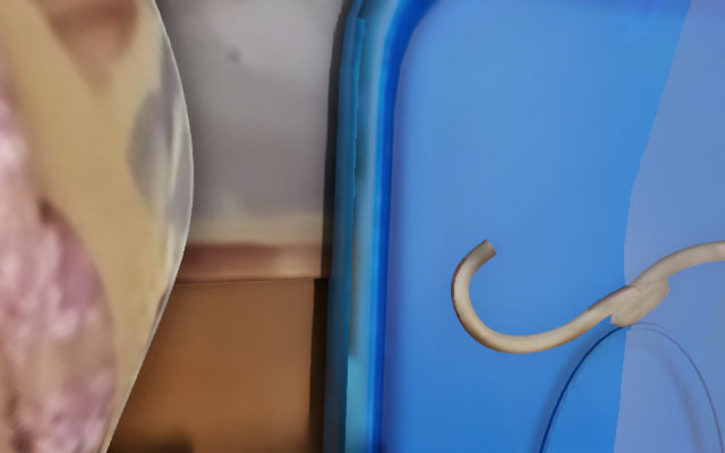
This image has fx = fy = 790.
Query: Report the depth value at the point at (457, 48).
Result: about 12.2 centimeters
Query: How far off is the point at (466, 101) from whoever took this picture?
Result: about 12.3 centimeters
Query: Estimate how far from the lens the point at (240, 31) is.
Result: about 11.6 centimeters
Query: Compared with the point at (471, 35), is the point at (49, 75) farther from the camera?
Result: no
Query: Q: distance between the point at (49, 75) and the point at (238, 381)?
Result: about 5.5 centimeters
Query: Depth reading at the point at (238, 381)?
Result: about 12.1 centimeters
